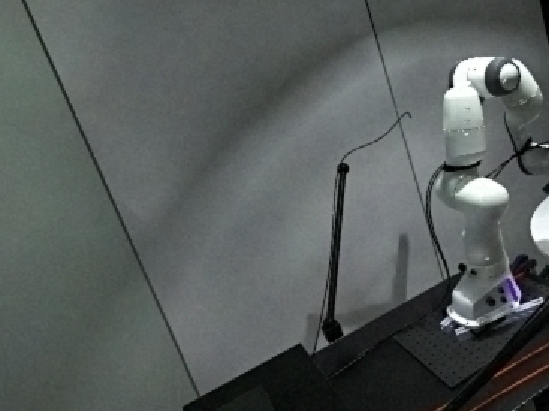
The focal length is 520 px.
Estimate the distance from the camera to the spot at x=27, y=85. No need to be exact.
Looks like 6 feet.
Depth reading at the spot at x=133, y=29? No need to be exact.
The spot at x=133, y=29 sits about 6 feet away.
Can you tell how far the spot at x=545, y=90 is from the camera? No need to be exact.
8 feet, roughly.
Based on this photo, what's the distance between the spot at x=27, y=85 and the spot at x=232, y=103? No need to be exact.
I'd say 2 feet.
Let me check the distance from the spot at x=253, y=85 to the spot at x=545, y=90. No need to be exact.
I'd say 5 feet.
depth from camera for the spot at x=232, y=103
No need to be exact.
7 feet.
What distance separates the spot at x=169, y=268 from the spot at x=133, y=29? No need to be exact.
It comes to 3 feet.
